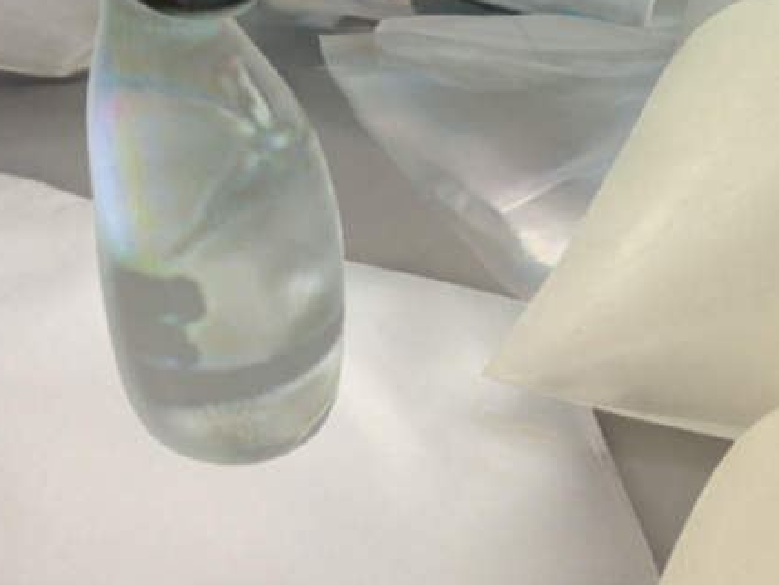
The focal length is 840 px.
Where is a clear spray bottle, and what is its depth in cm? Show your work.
Position in the image: (179, 177)
Opposite edges: (94, 216), (334, 195)
Apparent size = √((334 − 94)² + (216 − 195)²) = 241 px
Actual size ≈ 6.3 cm
Distance from the camera = focal length × actual size ÷ apparent size = 840 × 6.3 ÷ 241 = 22.0 cm
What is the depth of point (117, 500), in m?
0.262
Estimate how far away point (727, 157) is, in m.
0.277
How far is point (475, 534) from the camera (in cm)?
26.1
